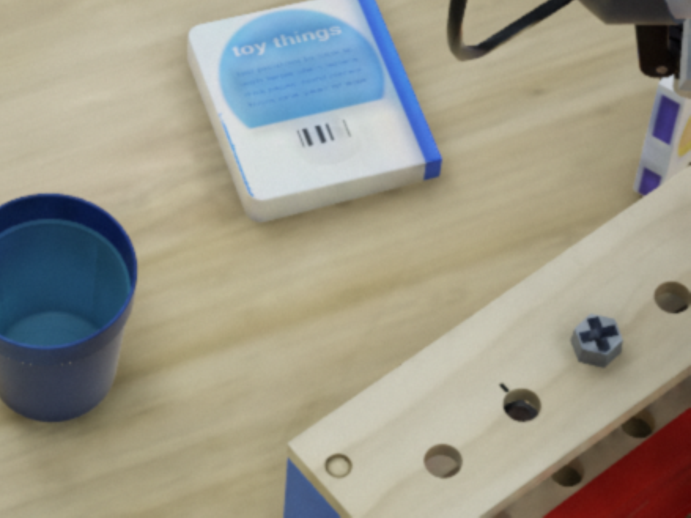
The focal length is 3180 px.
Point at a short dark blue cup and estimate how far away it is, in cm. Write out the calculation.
Pixel: (57, 268)
Opposite edges: (46, 193), (46, 421)
Size in pixels = 421 − 193 = 228 px
True size ≈ 10.1 cm
Distance = focal length × true size ÷ size in pixels = 3180 × 10.1 ÷ 228 = 140.9 cm
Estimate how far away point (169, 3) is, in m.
1.490
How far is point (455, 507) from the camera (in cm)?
121.7
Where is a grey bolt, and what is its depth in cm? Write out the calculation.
Pixel: (595, 339)
Opposite edges: (572, 334), (621, 346)
Size in pixels = √((621 − 572)² + (346 − 334)²) = 50 px
True size ≈ 1.9 cm
Distance = focal length × true size ÷ size in pixels = 3180 × 1.9 ÷ 50 = 120.8 cm
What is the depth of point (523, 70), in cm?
147.2
